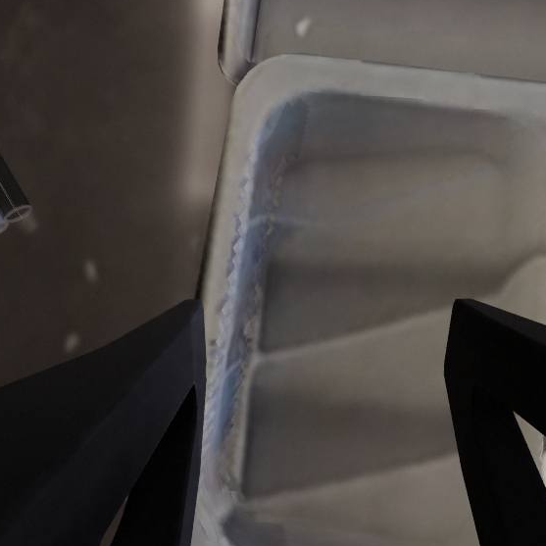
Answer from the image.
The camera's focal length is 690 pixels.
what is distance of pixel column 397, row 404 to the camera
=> Pixel column 397, row 404 sits about 22.6 cm away.
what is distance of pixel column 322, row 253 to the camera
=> Pixel column 322, row 253 sits about 24.8 cm away.
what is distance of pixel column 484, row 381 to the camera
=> Pixel column 484, row 381 sits about 9.2 cm away.
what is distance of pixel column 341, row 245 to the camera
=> Pixel column 341, row 245 sits about 24.7 cm away.
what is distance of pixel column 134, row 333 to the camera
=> Pixel column 134, row 333 sits about 8.0 cm away.
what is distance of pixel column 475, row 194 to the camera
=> Pixel column 475, row 194 sits about 23.6 cm away.
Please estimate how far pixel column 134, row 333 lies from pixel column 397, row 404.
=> 16.1 cm or so.
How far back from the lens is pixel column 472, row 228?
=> It's 23.3 cm away.
